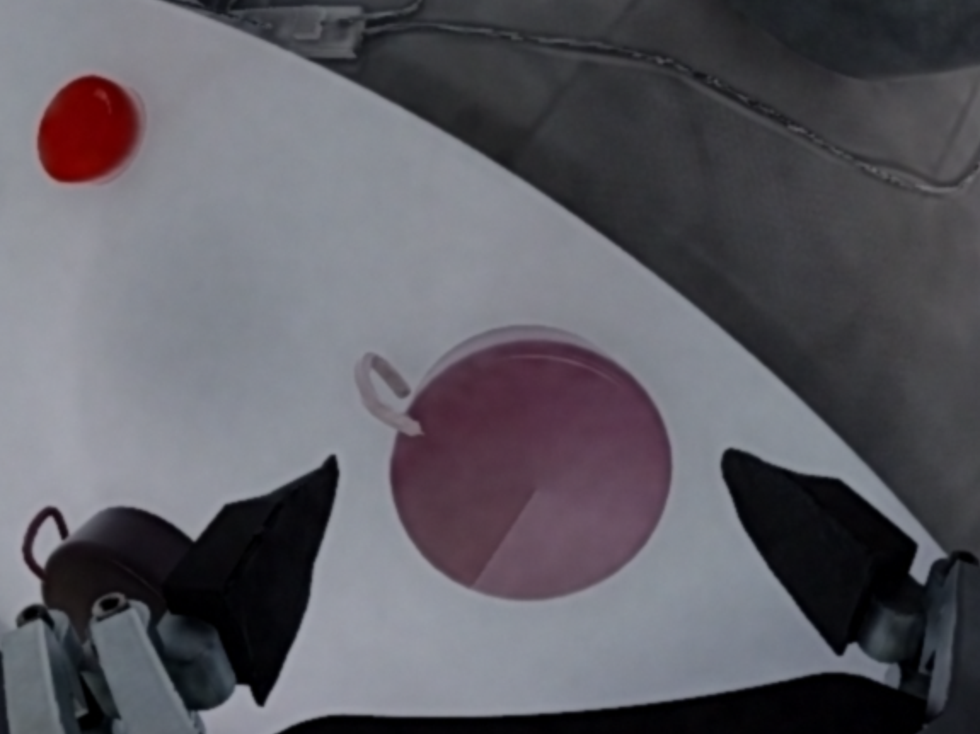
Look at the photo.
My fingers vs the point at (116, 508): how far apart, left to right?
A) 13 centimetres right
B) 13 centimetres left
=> B
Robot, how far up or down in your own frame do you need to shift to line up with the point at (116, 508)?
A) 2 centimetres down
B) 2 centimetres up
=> A
